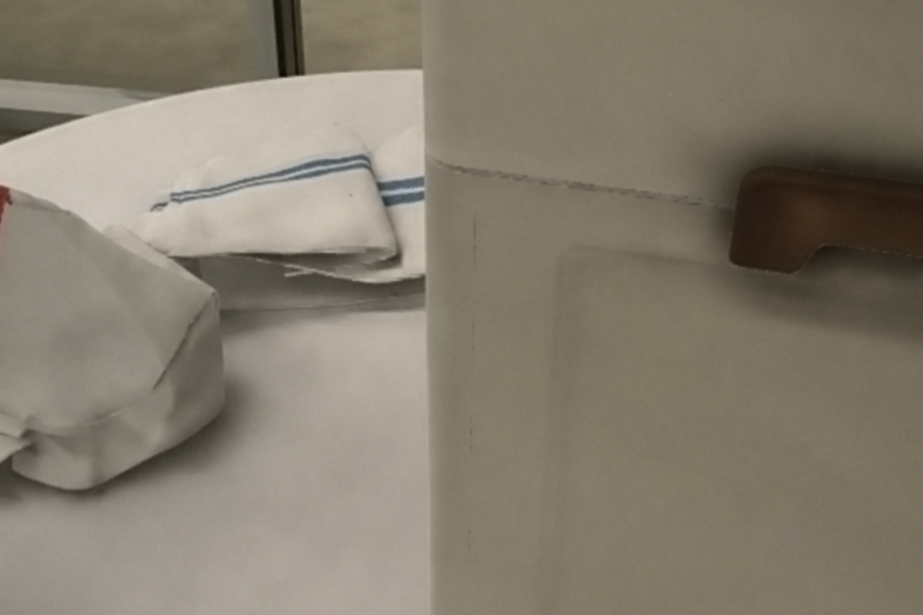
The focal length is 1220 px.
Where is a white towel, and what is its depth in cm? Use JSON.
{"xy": [48, 373], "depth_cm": 59.8}
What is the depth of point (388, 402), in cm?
65.6
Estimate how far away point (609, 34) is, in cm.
29.2
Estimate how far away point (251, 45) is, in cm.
227.1
